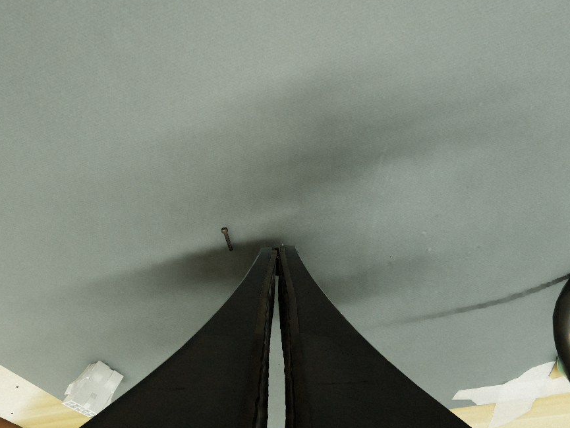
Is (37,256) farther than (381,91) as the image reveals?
Yes

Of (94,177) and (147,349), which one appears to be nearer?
(94,177)

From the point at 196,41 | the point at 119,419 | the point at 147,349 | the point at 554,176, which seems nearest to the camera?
the point at 119,419

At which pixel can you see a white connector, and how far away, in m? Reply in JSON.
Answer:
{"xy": [101, 385], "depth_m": 0.139}

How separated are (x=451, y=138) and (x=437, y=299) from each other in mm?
92

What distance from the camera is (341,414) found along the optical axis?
0.082 ft

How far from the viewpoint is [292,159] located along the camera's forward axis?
0.086 m

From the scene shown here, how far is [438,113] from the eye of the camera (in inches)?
3.18

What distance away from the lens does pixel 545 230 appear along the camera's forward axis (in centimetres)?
10.3

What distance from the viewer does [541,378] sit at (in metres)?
0.160

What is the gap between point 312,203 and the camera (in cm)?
9.5

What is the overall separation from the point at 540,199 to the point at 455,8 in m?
0.088

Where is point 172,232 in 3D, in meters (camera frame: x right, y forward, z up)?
(-0.056, 0.099, -0.010)

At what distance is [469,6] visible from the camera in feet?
0.225

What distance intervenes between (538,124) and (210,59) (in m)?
0.122

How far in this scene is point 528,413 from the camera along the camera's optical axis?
187 mm

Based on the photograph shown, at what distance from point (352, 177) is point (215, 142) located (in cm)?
5.8

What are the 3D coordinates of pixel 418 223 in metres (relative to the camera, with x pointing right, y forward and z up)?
(0.063, 0.100, -0.005)
